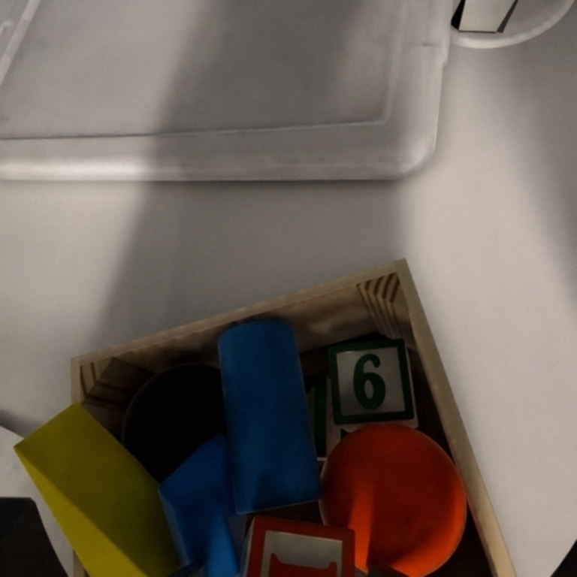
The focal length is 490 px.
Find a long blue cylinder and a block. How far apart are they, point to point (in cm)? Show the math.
Long blue cylinder: pixel (274, 410), depth ≈ 15.8 cm
Block: pixel (370, 397), depth ≈ 17.9 cm
Offset across the image ≈ 3.5 cm
Depth offset = 17.9 − 15.8 = 2.1 cm
Total distance = √(offset across the image² + depth offset²) = √(3.5² + 2.1²) = 4.1 cm
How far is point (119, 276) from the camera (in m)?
0.275
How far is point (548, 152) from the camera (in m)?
0.231
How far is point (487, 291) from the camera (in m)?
0.215
